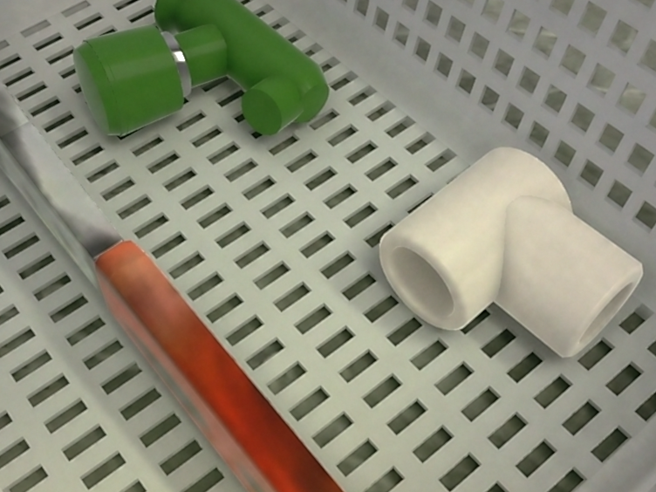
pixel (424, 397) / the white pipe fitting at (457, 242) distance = 4.5 cm.
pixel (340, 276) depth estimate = 25.5 cm.
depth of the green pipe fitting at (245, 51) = 28.2 cm.
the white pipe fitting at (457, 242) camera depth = 22.1 cm.
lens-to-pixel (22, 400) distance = 23.1 cm.
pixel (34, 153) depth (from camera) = 22.4 cm.
